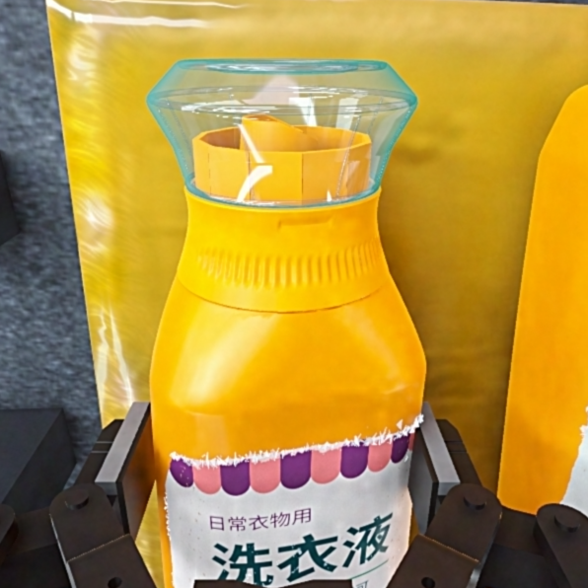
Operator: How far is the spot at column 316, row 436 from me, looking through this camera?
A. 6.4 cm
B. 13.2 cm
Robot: B
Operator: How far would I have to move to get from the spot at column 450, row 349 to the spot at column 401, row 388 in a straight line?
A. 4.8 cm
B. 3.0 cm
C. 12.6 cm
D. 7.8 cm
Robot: D
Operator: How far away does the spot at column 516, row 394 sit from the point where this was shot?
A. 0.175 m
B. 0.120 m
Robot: A
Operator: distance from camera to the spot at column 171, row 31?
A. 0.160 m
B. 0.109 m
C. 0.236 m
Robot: A
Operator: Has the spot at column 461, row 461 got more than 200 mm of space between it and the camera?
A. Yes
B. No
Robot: B
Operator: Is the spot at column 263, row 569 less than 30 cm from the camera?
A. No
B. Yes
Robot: B
